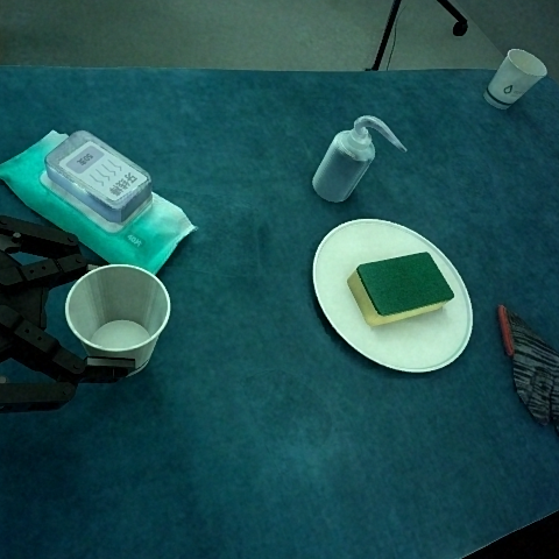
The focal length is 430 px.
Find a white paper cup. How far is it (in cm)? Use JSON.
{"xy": [94, 303], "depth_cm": 35.6}
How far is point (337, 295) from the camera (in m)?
0.499
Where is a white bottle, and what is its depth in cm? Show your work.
Position in the image: (333, 184)
Edge pixels: (323, 157), (360, 178)
Size in the image = √((360 − 323)² + (178 − 157)²) = 43 px
Actual size ≈ 5.3 cm
Distance from the camera = focal length × actual size / size in the image = 430 × 5.3 / 43 = 53.0 cm
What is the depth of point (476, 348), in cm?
51.6
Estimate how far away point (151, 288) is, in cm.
34.9
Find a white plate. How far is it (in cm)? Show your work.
Position in the image: (450, 325)
Edge pixels: (329, 232), (455, 358)
Size in the image = √((455 − 329)² + (358 − 232)²) = 178 px
Actual size ≈ 20.1 cm
Distance from the camera = focal length × actual size / size in the image = 430 × 20.1 / 178 = 48.6 cm
